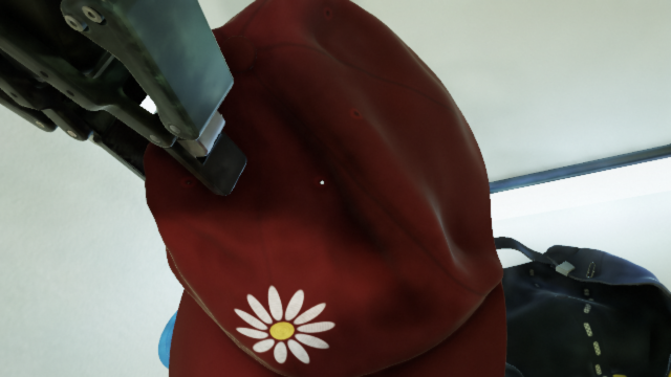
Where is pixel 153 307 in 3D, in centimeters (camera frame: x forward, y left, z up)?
(57.2, 22.3, -14.6)

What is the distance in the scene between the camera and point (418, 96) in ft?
0.75

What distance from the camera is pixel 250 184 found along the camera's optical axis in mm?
220

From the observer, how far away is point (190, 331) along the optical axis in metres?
0.27

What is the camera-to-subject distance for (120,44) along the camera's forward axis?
124mm

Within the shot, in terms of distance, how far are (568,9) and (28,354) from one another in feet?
2.02

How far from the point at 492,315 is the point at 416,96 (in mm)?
117

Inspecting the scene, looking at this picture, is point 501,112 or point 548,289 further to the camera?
point 501,112

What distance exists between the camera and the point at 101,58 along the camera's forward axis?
16.2 centimetres

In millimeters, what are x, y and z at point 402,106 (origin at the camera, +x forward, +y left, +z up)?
(218, -31, 38)

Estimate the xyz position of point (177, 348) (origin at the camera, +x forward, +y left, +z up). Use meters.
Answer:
(0.271, 0.091, -0.093)

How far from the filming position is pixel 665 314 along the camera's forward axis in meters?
0.45

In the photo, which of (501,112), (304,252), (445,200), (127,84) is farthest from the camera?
(501,112)

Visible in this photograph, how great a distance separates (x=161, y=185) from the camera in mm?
206

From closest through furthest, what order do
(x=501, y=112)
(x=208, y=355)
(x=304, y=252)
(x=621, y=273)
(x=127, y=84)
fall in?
1. (x=127, y=84)
2. (x=304, y=252)
3. (x=208, y=355)
4. (x=621, y=273)
5. (x=501, y=112)

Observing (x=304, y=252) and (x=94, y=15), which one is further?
(x=304, y=252)

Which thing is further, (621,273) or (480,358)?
(621,273)

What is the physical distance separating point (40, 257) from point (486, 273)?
1.409 ft

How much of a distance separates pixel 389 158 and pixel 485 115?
40.7 cm

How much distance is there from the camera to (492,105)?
0.55 metres

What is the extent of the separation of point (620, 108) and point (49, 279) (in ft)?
2.08

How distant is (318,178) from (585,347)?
36.6 centimetres

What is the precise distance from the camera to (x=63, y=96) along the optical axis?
0.648ft
